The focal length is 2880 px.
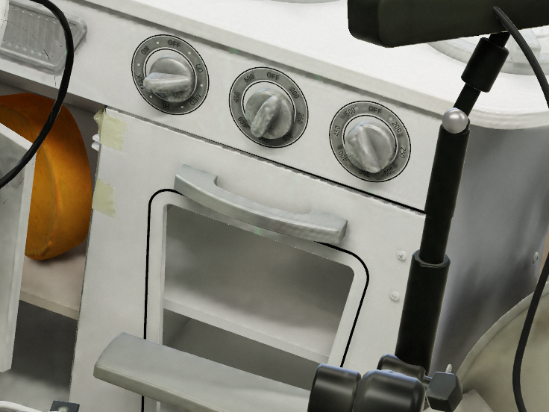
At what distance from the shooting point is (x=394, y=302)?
1.971 metres

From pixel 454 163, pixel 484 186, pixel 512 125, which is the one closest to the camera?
pixel 454 163

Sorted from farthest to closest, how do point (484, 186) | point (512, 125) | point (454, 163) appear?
point (484, 186), point (512, 125), point (454, 163)

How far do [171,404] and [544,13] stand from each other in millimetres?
550

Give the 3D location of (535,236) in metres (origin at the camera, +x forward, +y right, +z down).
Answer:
(2.216, 0.201, 0.024)

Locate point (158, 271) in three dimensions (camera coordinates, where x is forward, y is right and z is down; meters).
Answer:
(2.042, -0.082, 0.046)

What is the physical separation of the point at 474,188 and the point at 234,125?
0.173 m

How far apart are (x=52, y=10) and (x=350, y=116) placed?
0.765 ft

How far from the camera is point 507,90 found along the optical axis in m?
1.911

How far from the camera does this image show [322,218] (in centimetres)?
195.8

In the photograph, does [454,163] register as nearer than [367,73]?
Yes

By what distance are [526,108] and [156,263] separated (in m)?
0.309

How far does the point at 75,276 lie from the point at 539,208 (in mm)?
359

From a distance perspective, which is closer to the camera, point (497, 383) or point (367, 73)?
point (367, 73)

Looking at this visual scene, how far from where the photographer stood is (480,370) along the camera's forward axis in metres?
2.016

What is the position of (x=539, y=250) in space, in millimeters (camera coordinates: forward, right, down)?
(2245, 207, 35)

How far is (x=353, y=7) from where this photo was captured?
151.0 cm

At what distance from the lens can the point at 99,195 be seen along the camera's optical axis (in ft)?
6.680

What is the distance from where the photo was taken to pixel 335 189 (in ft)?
6.411

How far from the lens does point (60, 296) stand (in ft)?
6.923

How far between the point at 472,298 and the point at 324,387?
64.4 centimetres

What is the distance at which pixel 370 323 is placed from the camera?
1.986 m

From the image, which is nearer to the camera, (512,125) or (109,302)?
(512,125)
